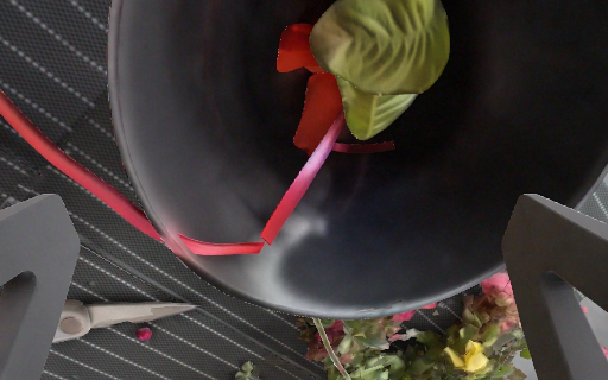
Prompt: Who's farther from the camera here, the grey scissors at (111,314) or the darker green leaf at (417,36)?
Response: grey scissors

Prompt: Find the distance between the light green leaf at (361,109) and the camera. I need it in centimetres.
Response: 23.7

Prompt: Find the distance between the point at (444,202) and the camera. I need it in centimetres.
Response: 25.0

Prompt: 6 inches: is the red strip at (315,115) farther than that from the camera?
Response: yes

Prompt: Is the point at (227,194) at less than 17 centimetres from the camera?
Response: no

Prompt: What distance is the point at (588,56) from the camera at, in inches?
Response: 7.8

